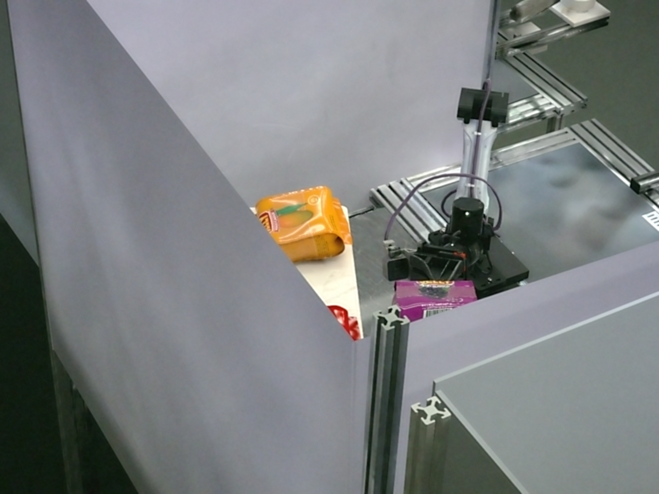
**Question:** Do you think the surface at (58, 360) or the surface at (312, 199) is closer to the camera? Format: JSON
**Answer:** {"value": "surface at (312, 199)"}

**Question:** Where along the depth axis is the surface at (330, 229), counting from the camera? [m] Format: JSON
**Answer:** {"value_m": 2.52}

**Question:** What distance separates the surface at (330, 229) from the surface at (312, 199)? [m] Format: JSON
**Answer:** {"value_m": 0.09}

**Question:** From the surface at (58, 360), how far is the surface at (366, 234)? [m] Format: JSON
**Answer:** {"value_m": 0.70}

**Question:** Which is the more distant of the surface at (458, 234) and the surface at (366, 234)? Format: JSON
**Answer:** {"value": "surface at (366, 234)"}

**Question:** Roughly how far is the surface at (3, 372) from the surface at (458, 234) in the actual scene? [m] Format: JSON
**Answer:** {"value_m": 1.66}

